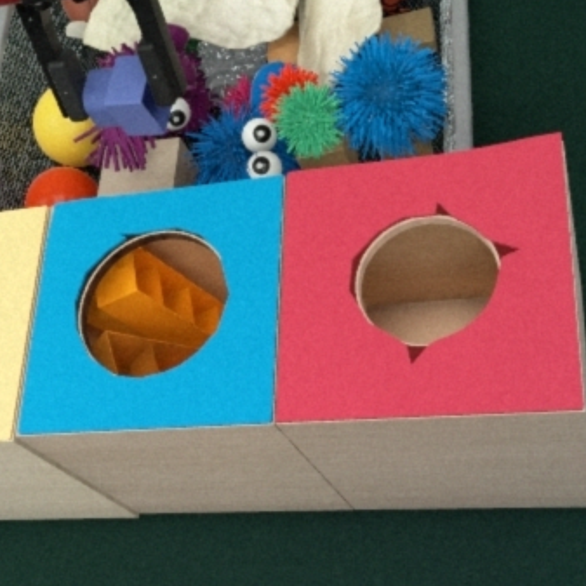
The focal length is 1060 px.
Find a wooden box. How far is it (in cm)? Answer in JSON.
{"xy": [433, 296], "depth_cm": 60.7}
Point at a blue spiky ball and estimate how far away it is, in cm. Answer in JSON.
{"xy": [404, 98], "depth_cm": 60.0}
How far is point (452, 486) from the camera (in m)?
0.524
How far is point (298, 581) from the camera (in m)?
0.575
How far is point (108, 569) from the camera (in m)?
0.617
